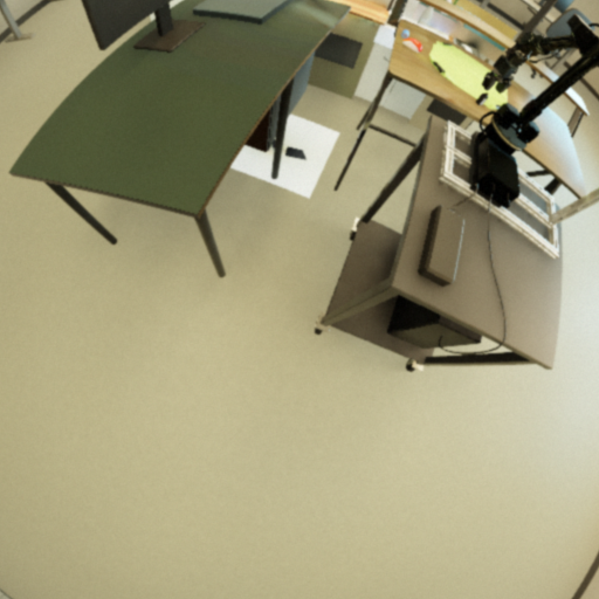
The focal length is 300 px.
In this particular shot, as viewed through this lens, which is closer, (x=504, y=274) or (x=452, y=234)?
(x=452, y=234)

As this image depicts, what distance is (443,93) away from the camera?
0.608 m

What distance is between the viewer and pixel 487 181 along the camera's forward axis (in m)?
0.480

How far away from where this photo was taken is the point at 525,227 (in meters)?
0.545

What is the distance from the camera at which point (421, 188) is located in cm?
53.3

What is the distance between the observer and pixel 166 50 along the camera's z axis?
0.606 meters

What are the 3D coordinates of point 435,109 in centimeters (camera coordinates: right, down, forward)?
(73.5, -100.9, 128.7)

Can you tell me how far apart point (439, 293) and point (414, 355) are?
632mm

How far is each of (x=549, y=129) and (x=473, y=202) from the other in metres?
0.663

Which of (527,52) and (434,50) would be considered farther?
(434,50)

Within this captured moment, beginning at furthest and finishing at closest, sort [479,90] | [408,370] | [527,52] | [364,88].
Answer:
1. [364,88]
2. [408,370]
3. [479,90]
4. [527,52]

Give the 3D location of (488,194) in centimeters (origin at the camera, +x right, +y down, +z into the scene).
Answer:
(38.2, -20.9, 50.5)

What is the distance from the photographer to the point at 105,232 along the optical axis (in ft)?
3.291

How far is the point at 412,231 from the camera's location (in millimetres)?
510

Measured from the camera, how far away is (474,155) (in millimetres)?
526

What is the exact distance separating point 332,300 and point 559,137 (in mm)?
1076

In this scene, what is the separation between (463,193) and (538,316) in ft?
1.051

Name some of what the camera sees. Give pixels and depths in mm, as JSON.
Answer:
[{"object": "power supply brick", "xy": [434, 253], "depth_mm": 469}]
